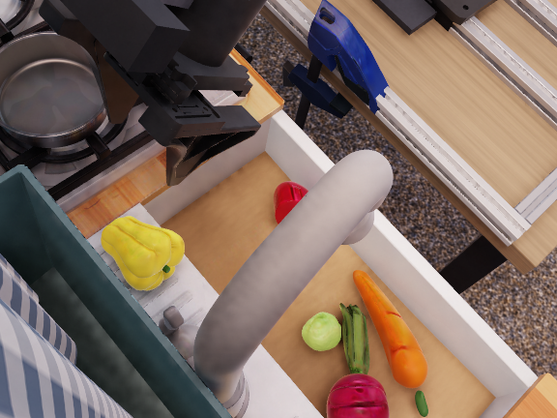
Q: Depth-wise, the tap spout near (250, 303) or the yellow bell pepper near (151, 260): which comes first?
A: The tap spout.
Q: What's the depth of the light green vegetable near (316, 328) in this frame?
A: 54.9cm.
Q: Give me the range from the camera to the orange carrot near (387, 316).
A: 56.3cm.
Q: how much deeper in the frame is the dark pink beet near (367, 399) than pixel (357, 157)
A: 20.9cm.
